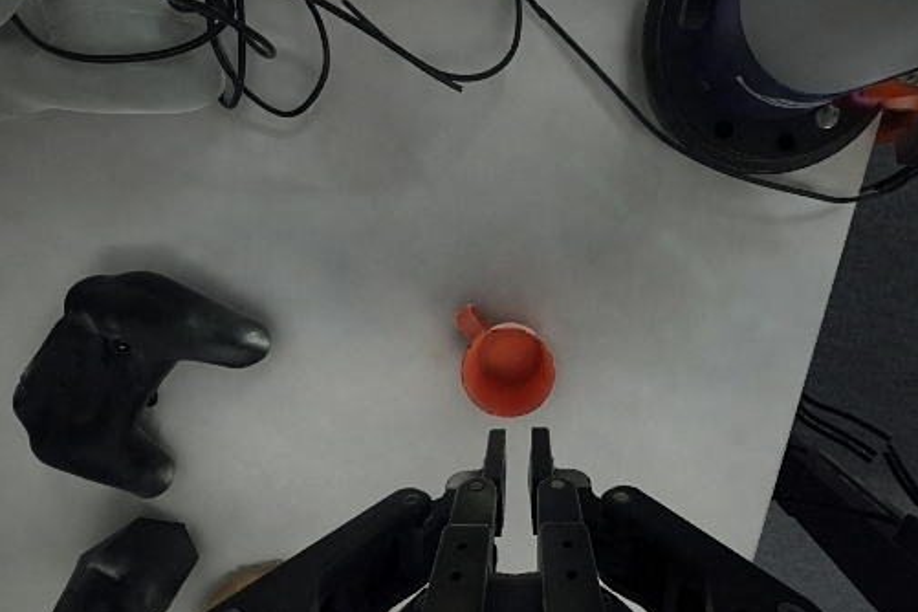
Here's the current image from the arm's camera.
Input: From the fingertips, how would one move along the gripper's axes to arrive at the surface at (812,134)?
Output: right by 6.9 inches, up by 5.6 inches, forward by 4.7 inches
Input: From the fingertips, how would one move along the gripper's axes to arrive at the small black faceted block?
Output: left by 9.9 inches, down by 5.5 inches, forward by 3.4 inches
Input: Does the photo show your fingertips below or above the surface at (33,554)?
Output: above
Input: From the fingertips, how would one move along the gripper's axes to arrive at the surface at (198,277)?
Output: left by 8.7 inches, up by 2.1 inches, forward by 5.4 inches
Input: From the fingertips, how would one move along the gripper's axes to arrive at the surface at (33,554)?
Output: left by 14.7 inches, down by 6.3 inches, forward by 5.3 inches
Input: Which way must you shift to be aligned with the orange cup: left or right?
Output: left
